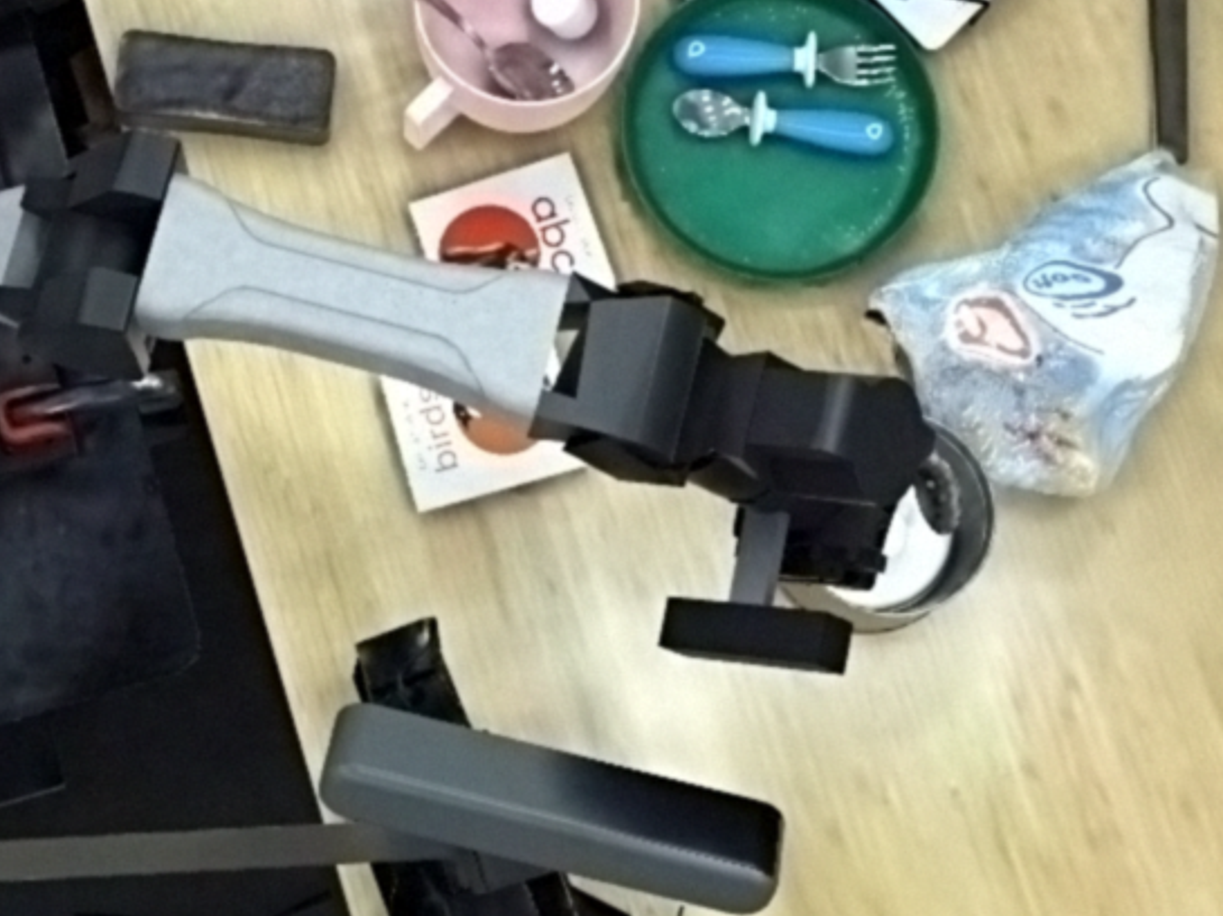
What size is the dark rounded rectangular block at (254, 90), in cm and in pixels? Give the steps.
Real size ~ 12.9 cm
Edges: (114, 76), (336, 99)
Size in pixels = sqrt((336 - 114)**2 + (99 - 76)**2) = 223 px
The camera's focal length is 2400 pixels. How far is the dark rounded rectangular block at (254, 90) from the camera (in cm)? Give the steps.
Depth = focal length * real size / size in pixels = 2400 * 12.9 / 223 = 138.8 cm
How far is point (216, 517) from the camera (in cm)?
213.4
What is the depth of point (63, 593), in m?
1.409
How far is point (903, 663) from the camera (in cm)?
136.3
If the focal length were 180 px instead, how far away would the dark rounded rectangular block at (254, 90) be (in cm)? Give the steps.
Depth = focal length * real size / size in pixels = 180 * 12.9 / 223 = 10.4 cm
